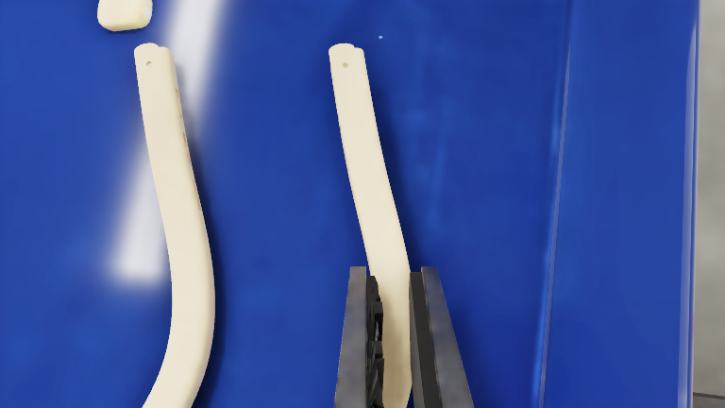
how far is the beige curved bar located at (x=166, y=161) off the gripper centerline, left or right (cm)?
6.6 cm left, more or less.
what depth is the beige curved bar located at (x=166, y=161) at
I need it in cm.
About 17.9 cm from the camera.
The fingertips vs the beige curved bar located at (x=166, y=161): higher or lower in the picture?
The fingertips are lower in the picture.
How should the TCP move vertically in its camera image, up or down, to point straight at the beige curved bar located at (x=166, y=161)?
Up, toward the beige curved bar located at (x=166, y=161).
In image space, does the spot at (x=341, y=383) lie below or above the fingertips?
In the photo, the spot at (x=341, y=383) is below the fingertips.
